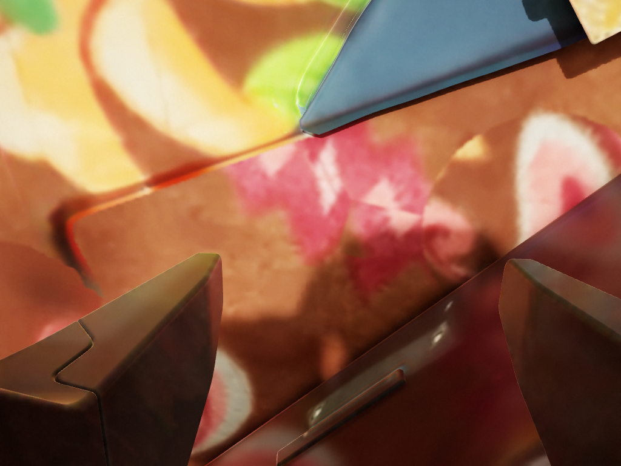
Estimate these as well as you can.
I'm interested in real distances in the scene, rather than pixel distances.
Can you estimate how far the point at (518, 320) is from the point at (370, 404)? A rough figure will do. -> approx. 13cm
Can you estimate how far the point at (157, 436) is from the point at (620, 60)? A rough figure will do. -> approx. 20cm
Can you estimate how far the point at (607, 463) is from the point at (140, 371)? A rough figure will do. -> approx. 6cm
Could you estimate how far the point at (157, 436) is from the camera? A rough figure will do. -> approx. 8cm
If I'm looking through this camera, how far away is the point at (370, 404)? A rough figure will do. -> approx. 23cm
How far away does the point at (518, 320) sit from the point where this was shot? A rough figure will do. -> approx. 10cm
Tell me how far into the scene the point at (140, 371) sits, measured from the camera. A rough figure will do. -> approx. 7cm
